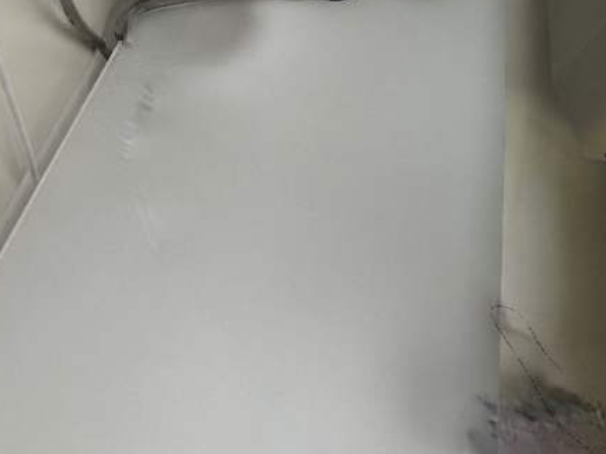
How far do you reckon the grey cable at (124,9) is from pixel (515,95)? (in cm) The distance is about 26.7 cm.
How far do you reckon pixel (533,433) is from pixel (592,353)? (in cm) The distance is about 5.7 cm.
How far do you reckon pixel (603,142) is from pixel (535,360)? (in cm) The distance is about 14.5 cm.
Tell which is farther away: the grey cable at (124,9) or pixel (592,353). The grey cable at (124,9) is deeper.
